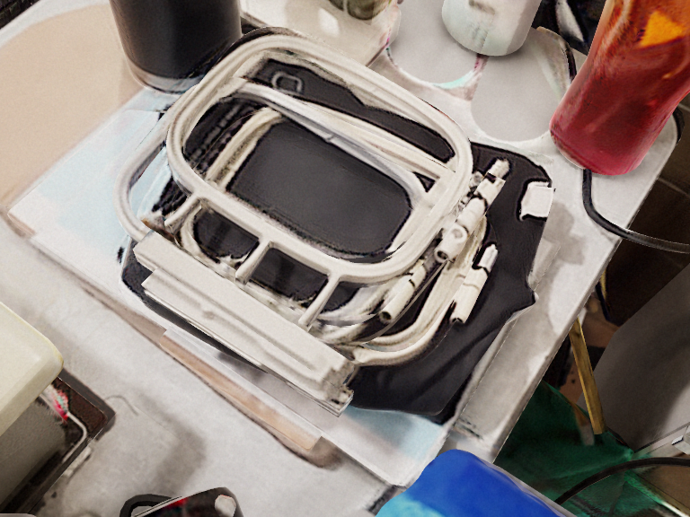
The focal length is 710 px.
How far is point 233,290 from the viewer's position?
37.0cm

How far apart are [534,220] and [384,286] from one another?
0.368ft

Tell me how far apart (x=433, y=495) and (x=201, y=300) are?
0.150m

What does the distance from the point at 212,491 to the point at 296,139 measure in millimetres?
258

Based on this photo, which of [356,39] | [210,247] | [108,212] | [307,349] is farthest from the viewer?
[356,39]

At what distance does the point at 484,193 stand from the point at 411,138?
6.7 cm

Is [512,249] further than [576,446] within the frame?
No

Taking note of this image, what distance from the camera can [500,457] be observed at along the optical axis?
0.660 meters

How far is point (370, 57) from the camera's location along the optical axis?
0.555m

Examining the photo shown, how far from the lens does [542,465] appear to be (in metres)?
0.688

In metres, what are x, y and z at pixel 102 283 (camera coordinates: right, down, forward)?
(-0.155, 0.016, 0.454)

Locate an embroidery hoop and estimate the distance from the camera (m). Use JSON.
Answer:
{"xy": [177, 293], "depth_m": 0.366}

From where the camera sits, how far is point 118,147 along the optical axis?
1.625 ft

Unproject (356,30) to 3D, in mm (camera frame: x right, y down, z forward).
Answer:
(9, -177, 550)

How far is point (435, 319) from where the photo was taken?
41.6 cm

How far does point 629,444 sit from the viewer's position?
28.60 inches

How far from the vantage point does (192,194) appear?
1.331 ft

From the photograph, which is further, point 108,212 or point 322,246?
point 108,212
